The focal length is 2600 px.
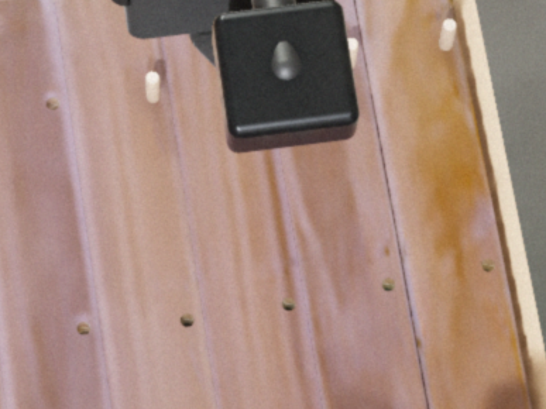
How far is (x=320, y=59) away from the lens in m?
0.821

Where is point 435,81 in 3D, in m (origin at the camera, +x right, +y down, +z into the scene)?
(0.065, -0.050, 1.049)

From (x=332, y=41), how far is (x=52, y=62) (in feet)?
0.819

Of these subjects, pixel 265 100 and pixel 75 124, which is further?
pixel 75 124

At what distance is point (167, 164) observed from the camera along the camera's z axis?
40.70 inches

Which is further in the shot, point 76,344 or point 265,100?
point 76,344

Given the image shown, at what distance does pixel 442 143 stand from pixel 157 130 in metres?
0.114

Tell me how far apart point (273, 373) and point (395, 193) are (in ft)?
0.291

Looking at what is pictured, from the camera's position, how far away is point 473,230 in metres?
1.027

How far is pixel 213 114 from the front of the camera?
104.2 centimetres

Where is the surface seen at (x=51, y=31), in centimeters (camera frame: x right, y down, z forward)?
(-9.0, -7.0, 105.3)

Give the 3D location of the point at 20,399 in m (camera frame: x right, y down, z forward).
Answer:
(-0.097, 0.075, 0.999)

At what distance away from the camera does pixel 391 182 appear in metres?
1.033

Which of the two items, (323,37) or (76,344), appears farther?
(76,344)

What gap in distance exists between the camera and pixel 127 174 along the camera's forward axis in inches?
40.63

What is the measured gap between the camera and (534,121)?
6.587 feet

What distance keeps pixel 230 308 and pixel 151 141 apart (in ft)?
0.251

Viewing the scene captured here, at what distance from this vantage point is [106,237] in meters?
1.022

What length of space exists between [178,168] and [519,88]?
3.324 ft

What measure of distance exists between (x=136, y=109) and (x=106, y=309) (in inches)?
3.34

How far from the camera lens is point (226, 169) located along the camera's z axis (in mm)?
1034
